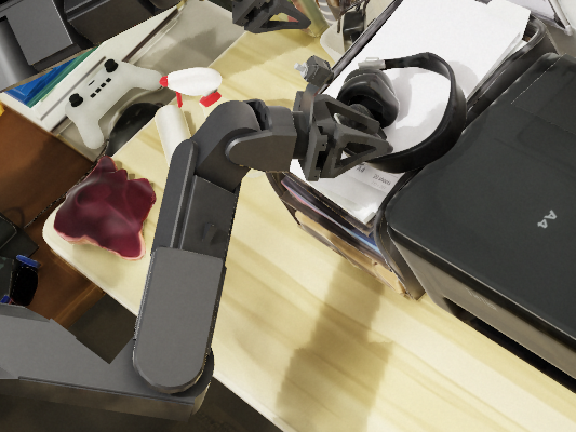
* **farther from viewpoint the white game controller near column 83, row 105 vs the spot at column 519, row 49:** the white game controller near column 83, row 105
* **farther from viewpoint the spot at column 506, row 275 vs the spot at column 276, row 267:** the spot at column 276, row 267
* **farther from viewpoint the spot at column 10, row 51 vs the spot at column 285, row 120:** the spot at column 10, row 51
